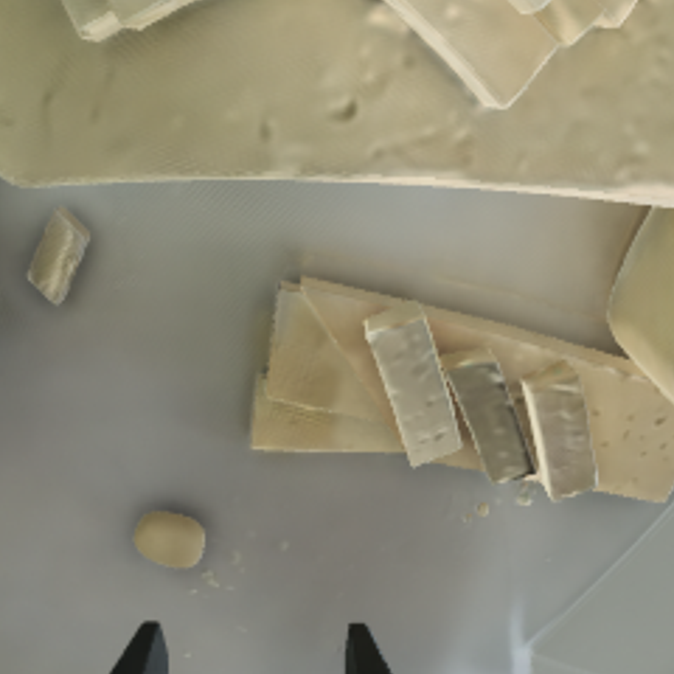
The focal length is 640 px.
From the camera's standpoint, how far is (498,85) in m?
0.099

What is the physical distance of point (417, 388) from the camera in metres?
0.196

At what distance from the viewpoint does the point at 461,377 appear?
0.646 ft

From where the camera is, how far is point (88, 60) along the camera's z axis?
4.08 inches

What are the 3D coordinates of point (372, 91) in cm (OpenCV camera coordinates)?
(0.7, -4.4, 11.0)

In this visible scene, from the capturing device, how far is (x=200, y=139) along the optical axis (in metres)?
0.112

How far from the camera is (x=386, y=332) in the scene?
0.620 ft

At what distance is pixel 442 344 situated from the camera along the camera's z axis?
20.6cm

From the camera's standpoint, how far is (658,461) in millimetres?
228

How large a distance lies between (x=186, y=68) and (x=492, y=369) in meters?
0.131

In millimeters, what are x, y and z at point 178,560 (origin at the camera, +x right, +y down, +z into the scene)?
(-61, 87, 231)

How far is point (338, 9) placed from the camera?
103mm

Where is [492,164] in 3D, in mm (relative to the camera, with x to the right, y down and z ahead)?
(30, -33, 116)
